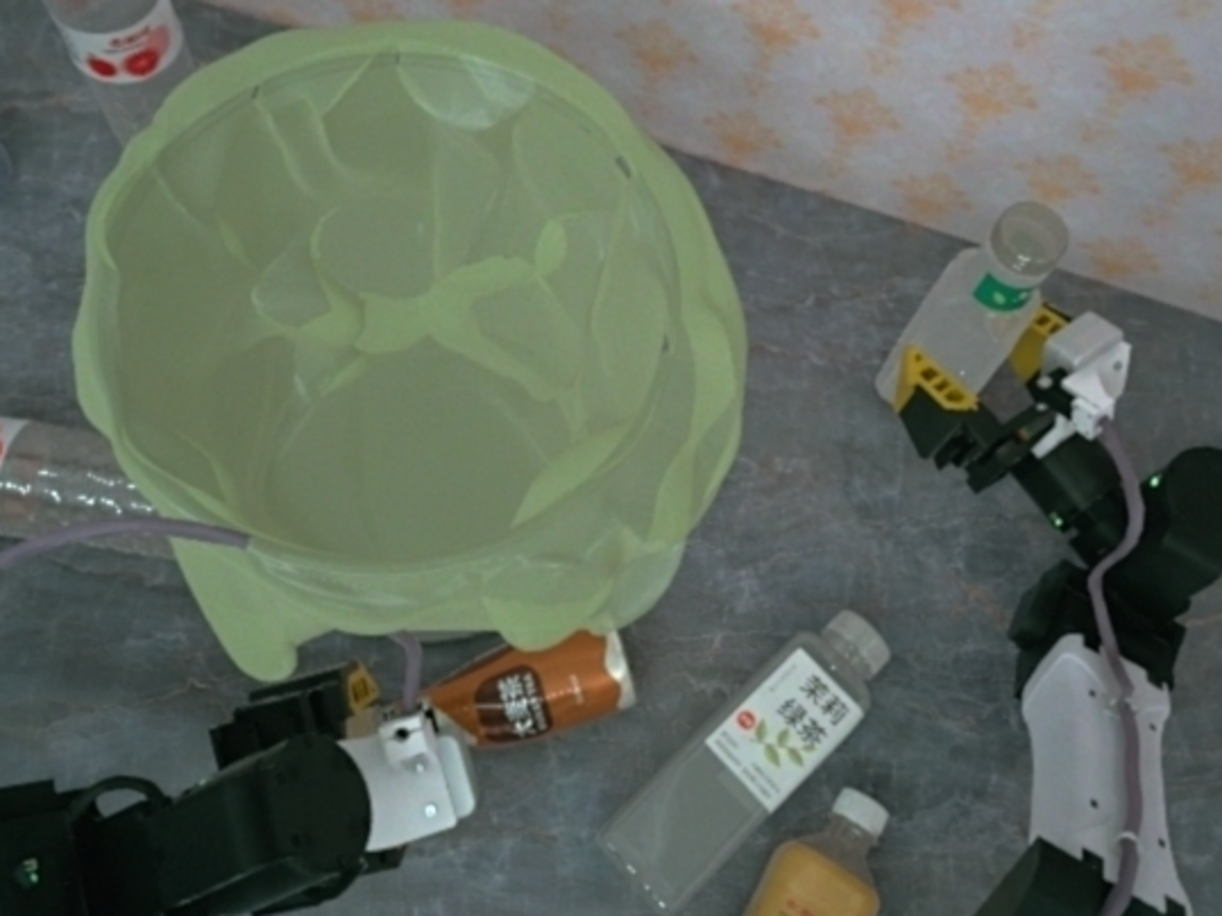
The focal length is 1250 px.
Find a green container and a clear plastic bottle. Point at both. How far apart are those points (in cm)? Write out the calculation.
Green container: at (411, 357), depth ≈ 80.7 cm
Clear plastic bottle: at (735, 778), depth ≈ 70.1 cm
Difference across the image ≈ 31.2 cm
Depth difference = 80.7 - 70.1 = 10.6 cm
Distance = √(difference across the image² + depth difference²) = √(31.2² + 10.6²) = 33.0 cm
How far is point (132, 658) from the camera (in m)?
0.742
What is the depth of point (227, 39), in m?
0.922
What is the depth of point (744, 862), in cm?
73.6
